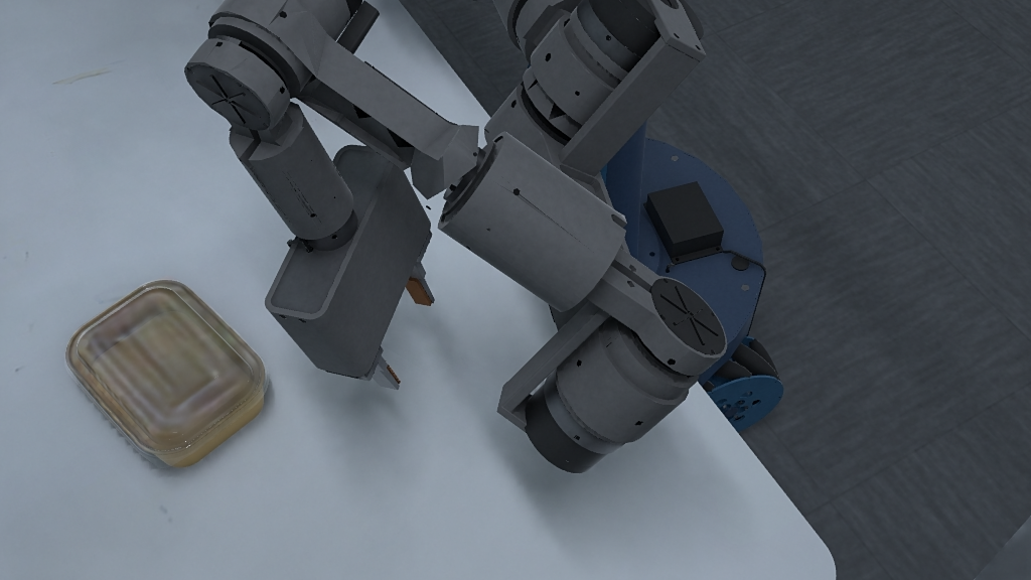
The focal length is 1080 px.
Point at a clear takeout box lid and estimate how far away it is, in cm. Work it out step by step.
Position in the image: (162, 357)
Edge pixels: (107, 418), (222, 317)
Size in pixels = √((222 − 107)² + (418 − 317)²) = 153 px
True size ≈ 12.5 cm
Distance from the camera = focal length × true size / size in pixels = 1080 × 12.5 / 153 = 88.2 cm
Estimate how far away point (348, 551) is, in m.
0.851
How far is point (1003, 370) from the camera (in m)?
1.871
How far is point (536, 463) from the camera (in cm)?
89.3
